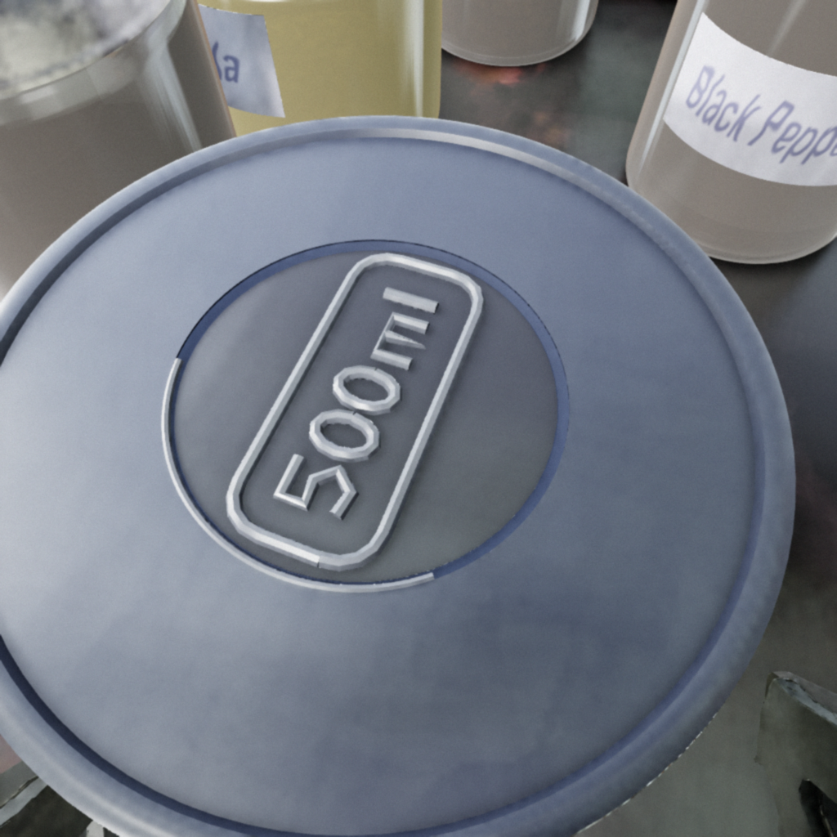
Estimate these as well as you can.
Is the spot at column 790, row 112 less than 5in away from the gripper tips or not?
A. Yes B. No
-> B
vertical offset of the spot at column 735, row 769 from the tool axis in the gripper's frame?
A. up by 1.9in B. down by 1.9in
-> B
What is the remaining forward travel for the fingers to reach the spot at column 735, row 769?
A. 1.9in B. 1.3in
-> B
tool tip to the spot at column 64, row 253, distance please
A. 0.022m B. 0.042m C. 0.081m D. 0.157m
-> C
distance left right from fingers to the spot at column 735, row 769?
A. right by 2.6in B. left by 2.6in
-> A
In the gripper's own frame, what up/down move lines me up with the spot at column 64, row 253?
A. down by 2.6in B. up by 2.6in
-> B
